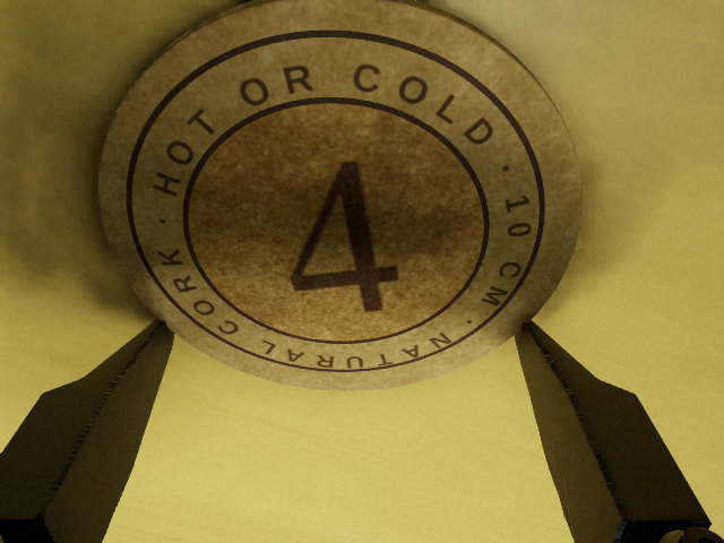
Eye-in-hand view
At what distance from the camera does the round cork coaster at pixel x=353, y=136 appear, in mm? 98 mm
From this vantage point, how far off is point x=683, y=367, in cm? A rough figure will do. 15 cm
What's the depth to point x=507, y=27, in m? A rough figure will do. 0.09 m
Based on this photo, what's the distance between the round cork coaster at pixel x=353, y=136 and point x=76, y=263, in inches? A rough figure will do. 3 in
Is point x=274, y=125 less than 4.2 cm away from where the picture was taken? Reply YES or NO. NO
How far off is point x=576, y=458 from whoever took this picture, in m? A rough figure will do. 0.10 m
